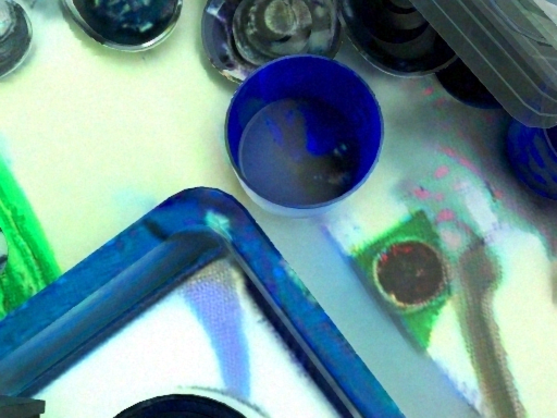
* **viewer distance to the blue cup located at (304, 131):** 0.261 m
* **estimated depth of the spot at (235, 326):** 0.232 m
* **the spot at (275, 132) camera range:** 0.261 m
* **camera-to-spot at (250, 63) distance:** 0.266 m
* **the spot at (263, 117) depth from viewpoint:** 0.262 m
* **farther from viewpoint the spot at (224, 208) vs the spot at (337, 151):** the spot at (337, 151)
